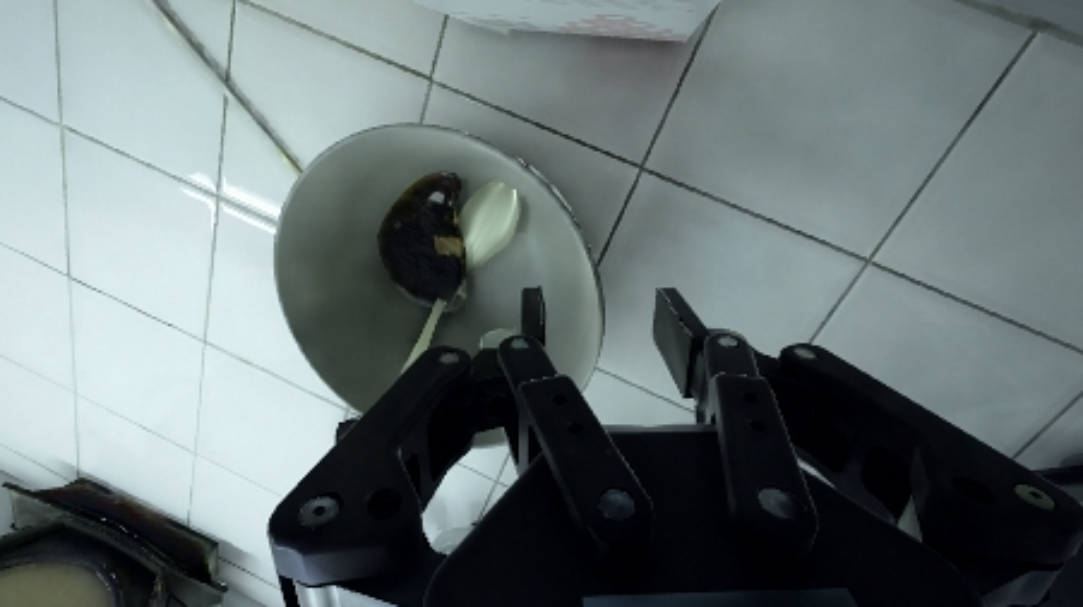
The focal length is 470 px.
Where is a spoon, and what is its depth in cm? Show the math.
Pixel: (495, 214)
Endpoints: (463, 205), (505, 246)
Span in the image = sqrt((505 - 463)^2 + (246 - 205)^2) = 59 px
True span: about 3.0 cm
Distance from the camera = focal length * true span / span in the image = 470 * 3.0 / 59 = 23.9 cm
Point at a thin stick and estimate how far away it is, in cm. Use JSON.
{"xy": [162, 13], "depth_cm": 24.3}
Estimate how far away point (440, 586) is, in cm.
6.8
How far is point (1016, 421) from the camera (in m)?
0.221
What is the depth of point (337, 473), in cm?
8.3
